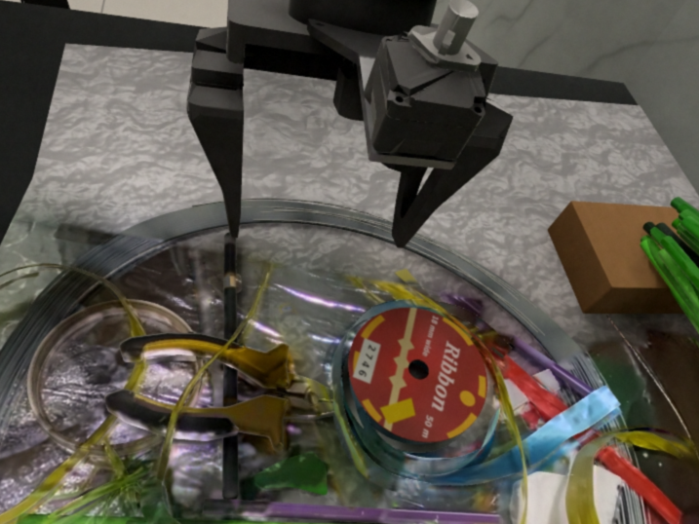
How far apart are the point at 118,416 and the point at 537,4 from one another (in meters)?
0.776

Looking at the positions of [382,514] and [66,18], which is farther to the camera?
[66,18]

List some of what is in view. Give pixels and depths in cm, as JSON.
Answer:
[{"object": "spiky green tuft", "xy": [117, 484], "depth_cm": 25.0}, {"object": "ribbon spool", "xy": [411, 349], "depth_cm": 30.6}, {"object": "tape ring", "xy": [53, 339], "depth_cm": 28.7}, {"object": "thin black rod", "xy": [229, 283], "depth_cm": 33.2}, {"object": "blue ribbon", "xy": [451, 475], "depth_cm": 29.4}]

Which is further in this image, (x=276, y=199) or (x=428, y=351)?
(x=276, y=199)

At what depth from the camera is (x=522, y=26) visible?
2.674 ft

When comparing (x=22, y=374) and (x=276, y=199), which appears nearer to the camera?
(x=22, y=374)

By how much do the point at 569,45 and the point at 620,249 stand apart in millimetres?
426

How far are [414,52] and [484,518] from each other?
9.61 inches

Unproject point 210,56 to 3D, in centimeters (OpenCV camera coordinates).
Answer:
(-5.7, -8.4, 22.3)

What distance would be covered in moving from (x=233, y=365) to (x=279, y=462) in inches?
2.20

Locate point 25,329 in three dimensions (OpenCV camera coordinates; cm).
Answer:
(-17.2, 3.6, 29.0)

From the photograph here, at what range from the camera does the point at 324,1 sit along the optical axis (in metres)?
0.193

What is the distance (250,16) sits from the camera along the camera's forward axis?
196 mm

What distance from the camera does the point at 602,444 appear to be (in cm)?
32.3

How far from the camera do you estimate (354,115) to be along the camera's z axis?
0.678ft

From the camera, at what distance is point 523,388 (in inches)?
13.35

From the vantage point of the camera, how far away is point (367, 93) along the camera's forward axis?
0.154 meters

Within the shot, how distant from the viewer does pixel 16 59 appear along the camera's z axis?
0.412 metres
